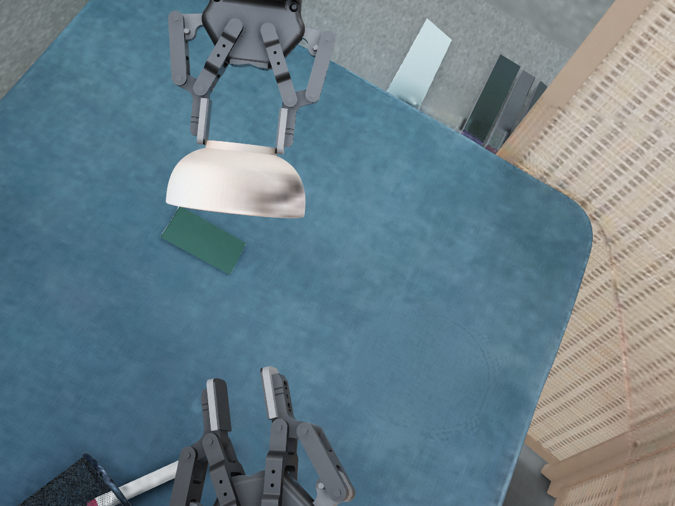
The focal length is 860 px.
Say the depth of the small green rectangle at pixel [204, 241]. No need to be exact. Write numbers in words.

Ninety-six centimetres.

Estimate the real-world distance between point [390, 477] and point [536, 204]. No need to be exact. Write numbers in words.

Forty-one centimetres.

what's the real distance the cream bowl at pixel [224, 179] to the small green rectangle at pixel [204, 241]
No need to be exact. Write numbers in words.

Thirty centimetres.

Check whether the distance from the camera to the cream bowl at pixel [224, 179] exceeds 100 centimetres. Return a boolean.

False

Which is the closer of the two, the black mesh pen cup at pixel [96, 467] or point [390, 477]?

The black mesh pen cup at pixel [96, 467].

What's the z-distance of point [617, 428] from the camera? No need to be exact. Write numbers in words.

One hundred forty-six centimetres.

Where along the depth axis is point [393, 488], counting from the camera? No need to be exact. Write numbers in words.

Ninety centimetres.

